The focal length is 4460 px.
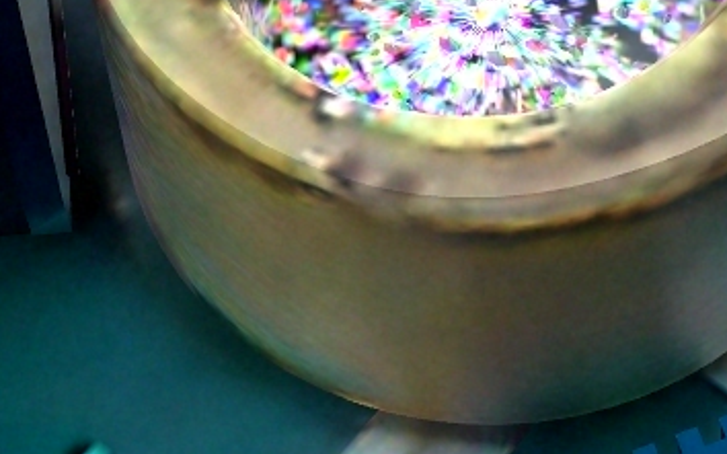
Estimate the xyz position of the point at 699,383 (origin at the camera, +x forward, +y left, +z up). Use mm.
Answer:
(547, -41, -19)

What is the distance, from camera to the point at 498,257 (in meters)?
0.505

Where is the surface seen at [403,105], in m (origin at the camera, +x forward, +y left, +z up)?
(0.545, -0.005, 0.015)

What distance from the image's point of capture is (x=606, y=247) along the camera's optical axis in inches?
19.96

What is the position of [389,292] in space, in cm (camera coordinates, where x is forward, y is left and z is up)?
(51.6, -0.3, -0.8)

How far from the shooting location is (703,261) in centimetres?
52.0

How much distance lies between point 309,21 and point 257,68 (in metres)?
0.051

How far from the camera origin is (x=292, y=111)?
0.501m

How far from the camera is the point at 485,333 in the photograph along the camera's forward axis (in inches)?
20.56

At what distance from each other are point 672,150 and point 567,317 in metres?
0.032

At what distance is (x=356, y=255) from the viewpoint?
51.0cm

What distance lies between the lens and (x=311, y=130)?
50.0 centimetres

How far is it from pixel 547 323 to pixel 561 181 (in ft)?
0.100

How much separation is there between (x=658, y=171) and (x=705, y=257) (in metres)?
0.026

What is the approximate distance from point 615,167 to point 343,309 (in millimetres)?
45

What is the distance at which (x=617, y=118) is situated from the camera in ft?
1.636

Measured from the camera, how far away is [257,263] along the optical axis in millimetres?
526
